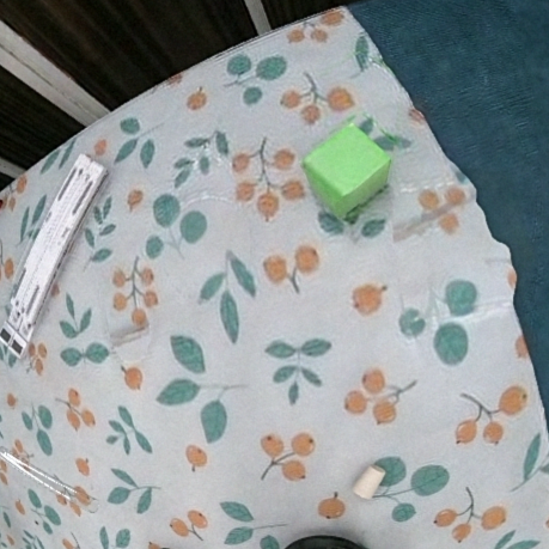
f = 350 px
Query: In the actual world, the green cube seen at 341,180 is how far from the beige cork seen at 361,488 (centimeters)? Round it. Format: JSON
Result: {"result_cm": 25}
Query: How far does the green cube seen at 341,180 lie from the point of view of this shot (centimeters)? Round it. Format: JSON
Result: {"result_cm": 25}
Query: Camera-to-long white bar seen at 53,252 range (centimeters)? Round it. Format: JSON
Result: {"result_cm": 35}
